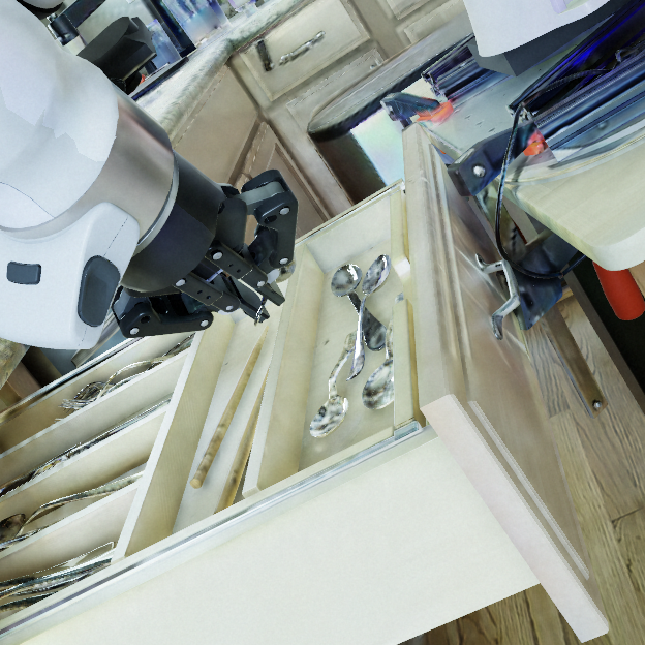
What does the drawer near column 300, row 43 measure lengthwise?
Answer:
around 29.7 cm
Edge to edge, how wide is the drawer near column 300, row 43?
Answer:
around 15.1 cm
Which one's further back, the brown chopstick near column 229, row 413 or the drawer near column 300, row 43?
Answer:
the drawer
